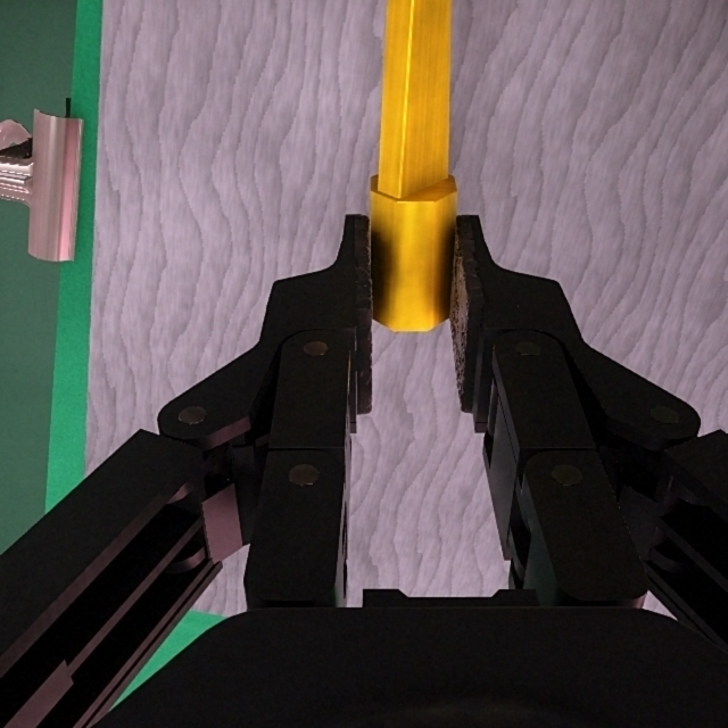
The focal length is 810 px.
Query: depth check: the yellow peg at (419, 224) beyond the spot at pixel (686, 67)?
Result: no
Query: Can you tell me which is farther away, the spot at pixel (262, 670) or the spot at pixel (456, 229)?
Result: spot at pixel (456, 229)
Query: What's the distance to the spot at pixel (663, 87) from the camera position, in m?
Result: 0.201
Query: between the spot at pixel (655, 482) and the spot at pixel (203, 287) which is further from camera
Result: spot at pixel (203, 287)
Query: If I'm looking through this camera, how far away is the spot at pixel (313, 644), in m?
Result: 0.076
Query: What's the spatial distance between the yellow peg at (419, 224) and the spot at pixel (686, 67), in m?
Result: 0.099
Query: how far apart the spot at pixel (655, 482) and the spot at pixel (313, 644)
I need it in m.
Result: 0.055
